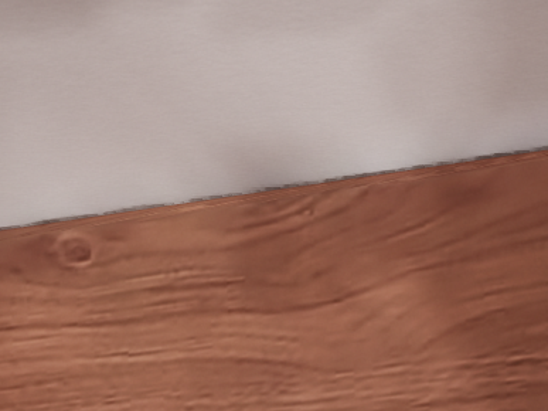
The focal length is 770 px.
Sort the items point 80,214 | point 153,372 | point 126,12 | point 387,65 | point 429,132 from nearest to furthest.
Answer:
point 126,12 → point 387,65 → point 429,132 → point 153,372 → point 80,214

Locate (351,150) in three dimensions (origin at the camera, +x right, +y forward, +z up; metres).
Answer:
(0.034, 0.331, 0.023)

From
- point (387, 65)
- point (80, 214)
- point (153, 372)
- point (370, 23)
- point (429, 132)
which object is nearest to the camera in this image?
point (370, 23)

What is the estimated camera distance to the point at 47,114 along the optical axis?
0.855 feet

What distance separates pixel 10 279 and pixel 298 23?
0.213m

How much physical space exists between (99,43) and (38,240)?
173 millimetres

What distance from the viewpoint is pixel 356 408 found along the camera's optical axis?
0.330 m

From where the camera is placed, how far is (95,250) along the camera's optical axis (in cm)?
36.3

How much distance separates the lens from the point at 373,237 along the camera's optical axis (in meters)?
0.349

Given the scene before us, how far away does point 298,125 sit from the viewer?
0.297 m

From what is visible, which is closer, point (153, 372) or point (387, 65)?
point (387, 65)

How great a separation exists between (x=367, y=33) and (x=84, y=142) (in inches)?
4.63

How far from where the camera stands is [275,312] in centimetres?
34.5

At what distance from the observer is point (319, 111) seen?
286mm

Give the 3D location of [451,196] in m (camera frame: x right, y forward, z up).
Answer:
(0.080, 0.350, 0.004)

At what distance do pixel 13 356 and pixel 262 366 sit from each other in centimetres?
11.5

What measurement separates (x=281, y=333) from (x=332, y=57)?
143 millimetres

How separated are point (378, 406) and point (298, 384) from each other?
0.116 feet

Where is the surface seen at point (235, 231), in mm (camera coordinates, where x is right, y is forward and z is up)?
(-18, 357, -12)

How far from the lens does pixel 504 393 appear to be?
32.5 cm

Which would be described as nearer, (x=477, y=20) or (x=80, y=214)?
(x=477, y=20)

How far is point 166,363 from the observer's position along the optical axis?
345 millimetres

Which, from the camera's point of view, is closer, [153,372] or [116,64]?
[116,64]
